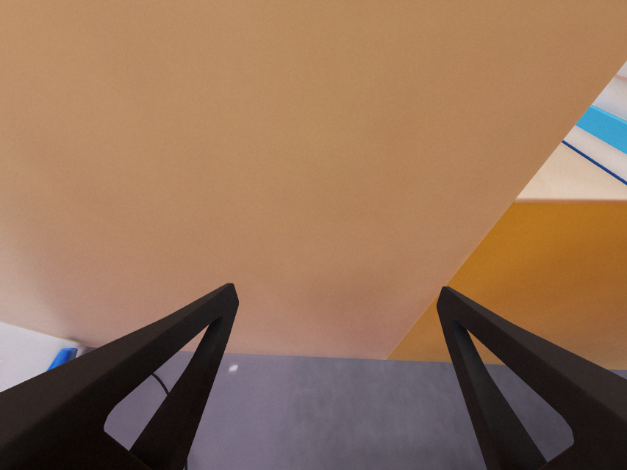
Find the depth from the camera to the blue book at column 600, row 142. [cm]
20.9 cm, roughly.

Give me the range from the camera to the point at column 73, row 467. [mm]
It's about 51 mm away.

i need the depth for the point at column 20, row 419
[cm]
I'd estimate 4.6 cm.

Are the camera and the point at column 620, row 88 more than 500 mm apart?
No.

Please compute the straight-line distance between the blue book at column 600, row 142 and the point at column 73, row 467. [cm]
Straight line: 43.0 cm.

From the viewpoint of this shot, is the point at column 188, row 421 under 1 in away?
No.

